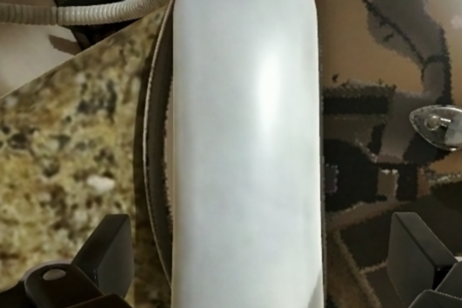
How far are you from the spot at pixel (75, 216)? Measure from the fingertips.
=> roughly 3.9 inches
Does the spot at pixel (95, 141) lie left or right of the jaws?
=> left
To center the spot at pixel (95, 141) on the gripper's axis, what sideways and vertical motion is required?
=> left by 2.7 inches and up by 0.6 inches
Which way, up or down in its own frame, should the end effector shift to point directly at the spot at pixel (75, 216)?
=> down
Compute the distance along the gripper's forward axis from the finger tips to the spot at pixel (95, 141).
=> roughly 2.3 inches
